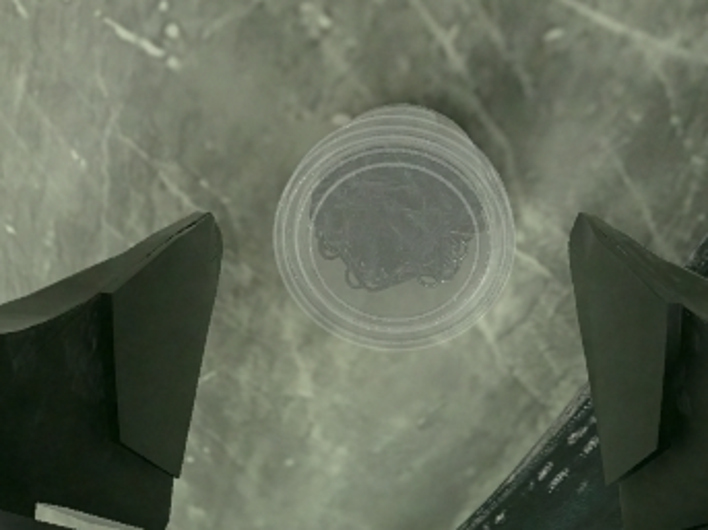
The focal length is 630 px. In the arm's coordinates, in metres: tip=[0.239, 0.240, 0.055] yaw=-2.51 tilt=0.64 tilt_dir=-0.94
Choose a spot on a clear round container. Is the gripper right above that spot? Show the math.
Clear round container: at (387, 112)
Where the gripper would land: (392, 200)
Offset right in the picture ≈ -0.002 m
Offset up in the picture ≈ 0.015 m
Picture right, in the arm's axes = (cos(yaw), sin(yaw)) = (cos(-2.51), sin(-2.51)) = (-0.807, -0.590)
Picture up, in the arm's axes = (-sin(yaw), cos(yaw)) = (0.590, -0.807)
Move = offset right * picture right + offset up * picture up = -0.002 * (-0.807, -0.590) + 0.015 * (0.590, -0.807) = (0.010, -0.011) m
New position = tip + move = (0.239, 0.240) + (0.010, -0.011) = (0.249, 0.229) m
Length of the move = sqrt(0.010^2 + (-0.011)^2) = 0.015 m
Lined up (within 0.02 m)? 0.015 < 0.02, so yes
